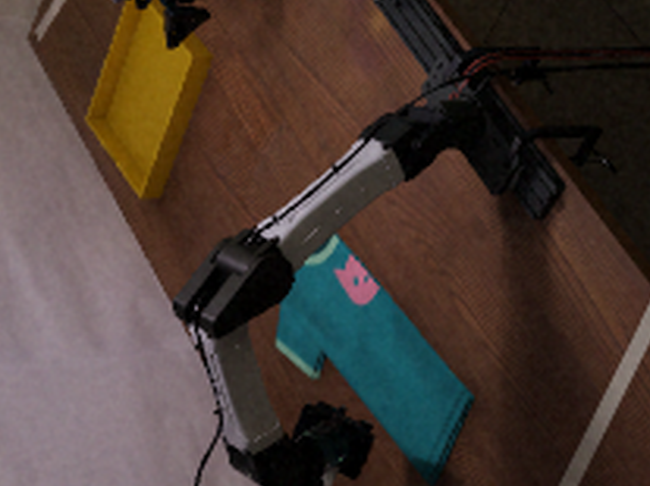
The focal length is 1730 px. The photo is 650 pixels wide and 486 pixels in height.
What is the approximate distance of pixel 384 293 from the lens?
8.011 feet

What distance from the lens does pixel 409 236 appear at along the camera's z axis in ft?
7.86

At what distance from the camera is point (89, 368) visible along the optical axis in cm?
273.6

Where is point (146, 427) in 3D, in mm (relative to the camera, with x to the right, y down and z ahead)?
(-276, 285, 2696)

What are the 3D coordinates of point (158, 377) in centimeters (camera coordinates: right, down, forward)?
(-26.5, 21.5, 278.3)

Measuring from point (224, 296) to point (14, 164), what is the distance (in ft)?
3.59

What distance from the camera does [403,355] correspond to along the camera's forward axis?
2.41 meters

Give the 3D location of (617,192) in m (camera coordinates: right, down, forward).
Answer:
(0.522, -0.090, 3.083)

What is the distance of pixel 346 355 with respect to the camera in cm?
251.3

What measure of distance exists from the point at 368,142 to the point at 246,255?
0.22 meters

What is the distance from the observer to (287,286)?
6.724ft

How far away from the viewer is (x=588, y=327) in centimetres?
213.3

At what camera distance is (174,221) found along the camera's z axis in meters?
2.88

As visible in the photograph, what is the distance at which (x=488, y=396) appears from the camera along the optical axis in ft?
7.51
